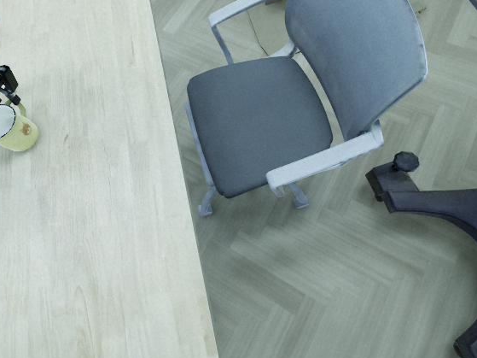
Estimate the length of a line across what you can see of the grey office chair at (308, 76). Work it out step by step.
True size ≈ 66.2 cm
Opposite edges: (197, 151), (412, 7)
Size in pixels = sqrt((412 - 197)^2 + (151 - 7)^2) = 259 px
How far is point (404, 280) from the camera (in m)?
1.12
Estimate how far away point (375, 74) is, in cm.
62.0
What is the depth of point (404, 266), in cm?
114.2
